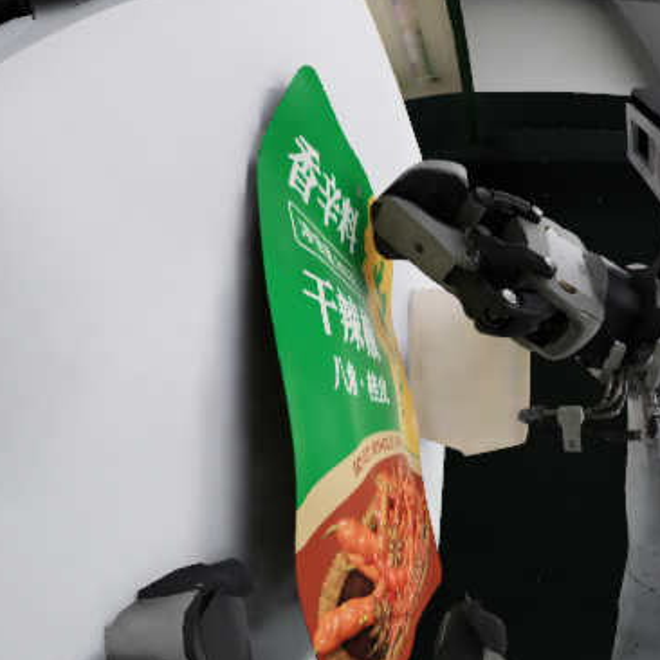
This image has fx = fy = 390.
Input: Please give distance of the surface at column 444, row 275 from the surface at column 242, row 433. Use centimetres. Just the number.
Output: 11
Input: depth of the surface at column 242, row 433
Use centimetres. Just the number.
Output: 10
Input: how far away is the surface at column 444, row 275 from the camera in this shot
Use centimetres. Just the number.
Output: 17
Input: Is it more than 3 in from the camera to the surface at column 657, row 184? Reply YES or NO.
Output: YES.
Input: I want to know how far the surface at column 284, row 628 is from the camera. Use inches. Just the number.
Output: 4
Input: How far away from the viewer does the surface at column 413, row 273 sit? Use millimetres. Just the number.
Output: 336
